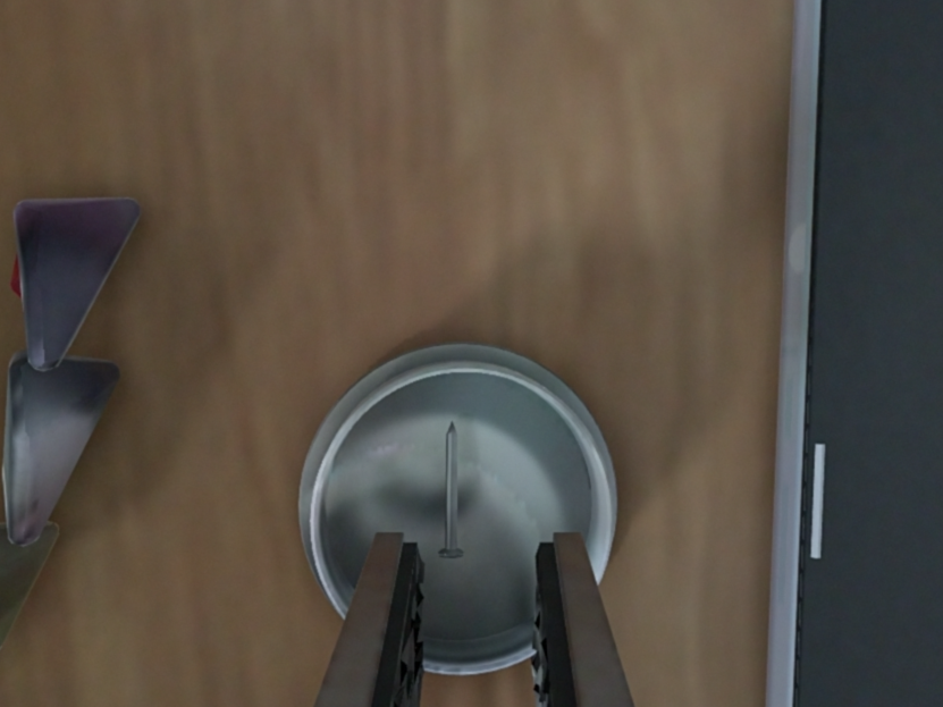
Operator: how far r the fingers from the silver nail at (451, 496)
Use centimeters.
Robot: Roughly 3.0 centimetres.
Operator: How much do the fingers need to go left or right to get in line with the spot at (27, 525) (centimeters)?
Robot: From here, 7.1 centimetres to the left.
Operator: right of the claw: the spot at (323, 510)?
Robot: No
Operator: How far forward, along the gripper's axis, is the spot at (27, 525) from the tips of the jaws (centimeters)?
Robot: 1.2 centimetres from the fingertips.
Operator: How far ahead of the fingertips is the spot at (323, 510), measured along the gripper's pointing direction (centimeters)?
Robot: 2.6 centimetres from the fingertips.
